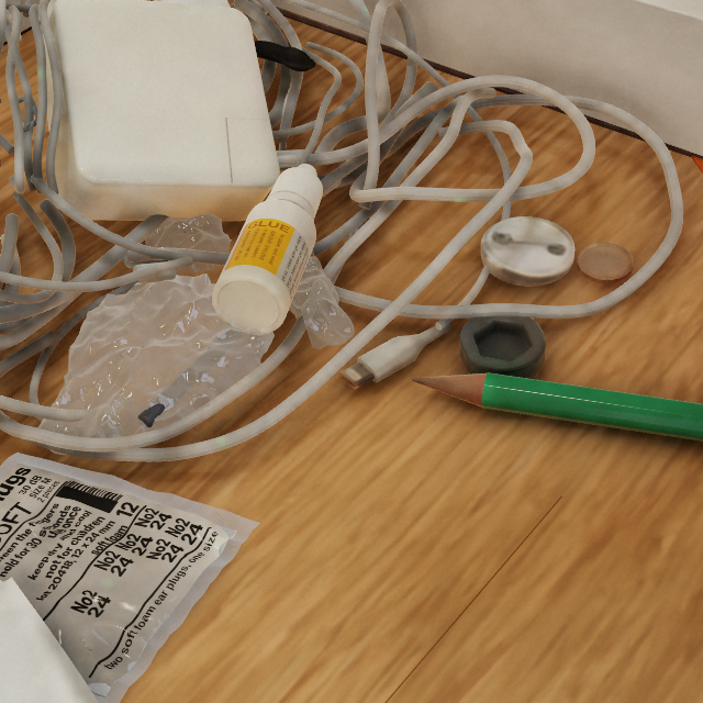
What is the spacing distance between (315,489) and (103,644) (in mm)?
77

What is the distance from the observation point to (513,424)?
42.1 cm

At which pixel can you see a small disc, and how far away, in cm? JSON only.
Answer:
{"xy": [600, 261], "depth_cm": 46.9}

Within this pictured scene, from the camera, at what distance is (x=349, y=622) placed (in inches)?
14.67

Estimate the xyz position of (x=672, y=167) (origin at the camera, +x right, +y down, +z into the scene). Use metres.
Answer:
(0.111, -0.064, 0.483)

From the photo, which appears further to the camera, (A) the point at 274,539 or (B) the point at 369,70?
(B) the point at 369,70

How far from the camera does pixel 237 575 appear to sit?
1.265ft

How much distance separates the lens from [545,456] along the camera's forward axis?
411 millimetres

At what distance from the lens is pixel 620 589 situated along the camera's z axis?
0.38 metres

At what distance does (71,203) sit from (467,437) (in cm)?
15.4

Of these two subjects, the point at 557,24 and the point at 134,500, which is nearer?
the point at 134,500

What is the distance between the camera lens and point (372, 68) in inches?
19.31

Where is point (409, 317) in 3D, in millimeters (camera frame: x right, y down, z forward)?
(19, -11, 458)

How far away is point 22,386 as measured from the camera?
444mm

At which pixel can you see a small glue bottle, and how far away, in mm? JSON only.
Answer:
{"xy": [253, 264], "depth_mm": 420}

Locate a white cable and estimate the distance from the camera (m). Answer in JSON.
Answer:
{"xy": [36, 433], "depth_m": 0.399}

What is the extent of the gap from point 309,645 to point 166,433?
0.256 ft

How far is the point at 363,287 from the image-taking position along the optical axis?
0.47 metres

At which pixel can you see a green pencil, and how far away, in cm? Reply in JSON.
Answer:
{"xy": [580, 400], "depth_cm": 41.3}

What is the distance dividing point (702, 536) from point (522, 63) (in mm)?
223

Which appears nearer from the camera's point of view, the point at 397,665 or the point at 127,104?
the point at 397,665
